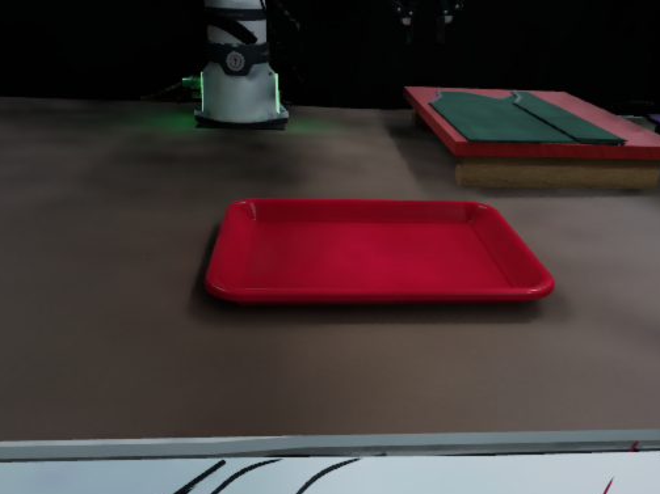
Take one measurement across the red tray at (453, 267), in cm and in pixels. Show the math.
Actual size ≈ 33.8 cm
Edge pixels: (212, 251), (532, 251)
Apparent size = 532 - 212 = 320 px
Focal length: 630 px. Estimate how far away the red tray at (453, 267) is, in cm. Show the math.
Distance = focal length × actual size / apparent size = 630 × 33.8 / 320 = 66.5 cm
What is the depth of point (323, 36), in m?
1.41
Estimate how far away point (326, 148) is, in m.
1.14
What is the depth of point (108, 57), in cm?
138.1
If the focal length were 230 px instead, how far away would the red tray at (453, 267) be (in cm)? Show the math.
Distance = focal length × actual size / apparent size = 230 × 33.8 / 320 = 24.3 cm
